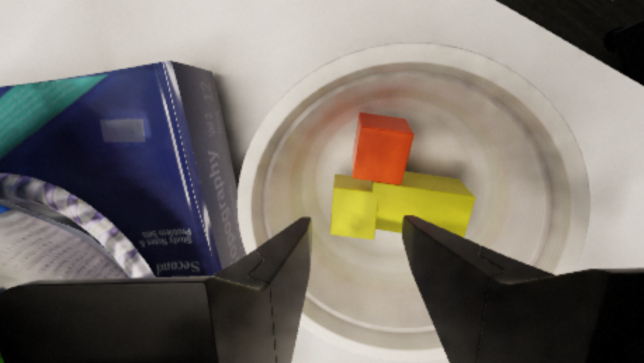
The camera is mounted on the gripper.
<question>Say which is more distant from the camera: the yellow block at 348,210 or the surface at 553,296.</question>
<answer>the yellow block at 348,210</answer>
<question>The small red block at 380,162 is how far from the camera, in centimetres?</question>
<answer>~14.1 cm</answer>
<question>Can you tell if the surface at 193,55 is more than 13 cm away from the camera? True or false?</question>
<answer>true</answer>
